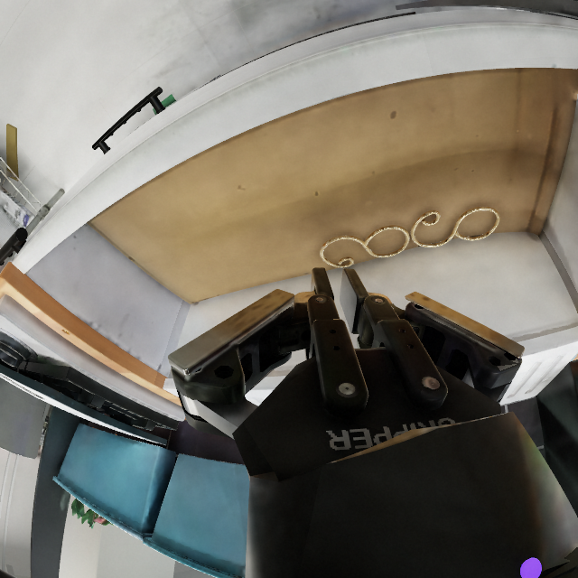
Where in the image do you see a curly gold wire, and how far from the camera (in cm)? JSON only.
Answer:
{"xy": [431, 222], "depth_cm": 18.2}

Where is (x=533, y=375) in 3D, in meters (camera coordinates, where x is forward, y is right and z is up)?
(0.149, 0.175, -0.062)

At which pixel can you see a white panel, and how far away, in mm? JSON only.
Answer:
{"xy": [4, 372], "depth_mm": 158}

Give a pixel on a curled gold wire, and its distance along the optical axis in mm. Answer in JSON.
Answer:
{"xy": [371, 236], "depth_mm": 195}

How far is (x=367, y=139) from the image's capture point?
0.134 meters

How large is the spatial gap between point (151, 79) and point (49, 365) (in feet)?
2.030

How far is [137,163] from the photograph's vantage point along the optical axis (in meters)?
0.074

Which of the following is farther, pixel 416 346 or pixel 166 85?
pixel 166 85

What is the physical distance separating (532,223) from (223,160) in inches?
8.74

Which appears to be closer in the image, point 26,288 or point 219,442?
point 26,288

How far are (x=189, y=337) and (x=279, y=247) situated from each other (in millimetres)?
124

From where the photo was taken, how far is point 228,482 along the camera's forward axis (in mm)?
233

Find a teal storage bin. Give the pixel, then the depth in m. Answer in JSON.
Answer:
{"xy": [140, 483], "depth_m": 0.258}

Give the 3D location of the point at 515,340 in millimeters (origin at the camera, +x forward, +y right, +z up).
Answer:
(136, 137, -31)

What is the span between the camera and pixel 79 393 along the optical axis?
20.0cm

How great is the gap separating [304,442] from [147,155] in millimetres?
90

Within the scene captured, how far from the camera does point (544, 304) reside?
137 millimetres

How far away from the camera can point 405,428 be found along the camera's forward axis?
6.6cm

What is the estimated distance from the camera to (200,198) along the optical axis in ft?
0.565

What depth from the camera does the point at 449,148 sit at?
5.24 inches
